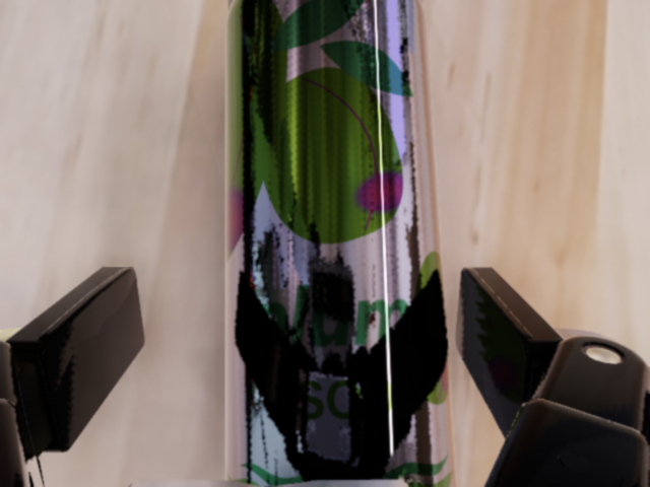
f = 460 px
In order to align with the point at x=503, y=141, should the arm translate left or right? right
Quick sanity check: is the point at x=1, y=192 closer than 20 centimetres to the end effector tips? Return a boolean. true
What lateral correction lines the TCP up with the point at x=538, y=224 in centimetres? 7.3 centimetres right
